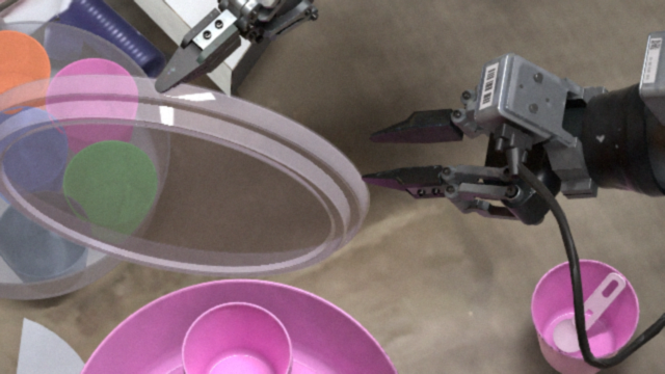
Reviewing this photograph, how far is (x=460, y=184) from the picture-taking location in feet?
4.868

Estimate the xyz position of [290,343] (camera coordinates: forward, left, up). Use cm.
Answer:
(178.3, 3.0, -11.2)

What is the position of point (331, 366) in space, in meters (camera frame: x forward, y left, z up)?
(1.866, 0.000, -0.134)

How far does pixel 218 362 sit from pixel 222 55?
393 mm

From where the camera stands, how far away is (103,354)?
180.5cm

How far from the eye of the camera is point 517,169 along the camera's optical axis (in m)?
1.417

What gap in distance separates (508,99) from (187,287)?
46.5 centimetres

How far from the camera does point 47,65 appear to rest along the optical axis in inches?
75.76

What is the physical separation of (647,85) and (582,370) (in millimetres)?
514

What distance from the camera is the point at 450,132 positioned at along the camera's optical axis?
152.5cm

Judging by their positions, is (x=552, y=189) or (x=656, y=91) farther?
(x=552, y=189)

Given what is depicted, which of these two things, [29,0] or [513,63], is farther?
[29,0]

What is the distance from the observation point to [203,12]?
1.899 m

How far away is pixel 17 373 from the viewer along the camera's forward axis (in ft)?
6.132

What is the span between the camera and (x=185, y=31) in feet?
6.277

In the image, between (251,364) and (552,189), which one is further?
(251,364)

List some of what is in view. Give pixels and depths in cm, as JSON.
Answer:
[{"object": "spoon", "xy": [599, 302], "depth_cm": 184.4}, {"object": "clear round lid", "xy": [257, 176], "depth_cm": 156.3}]

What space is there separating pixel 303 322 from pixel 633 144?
1.574ft
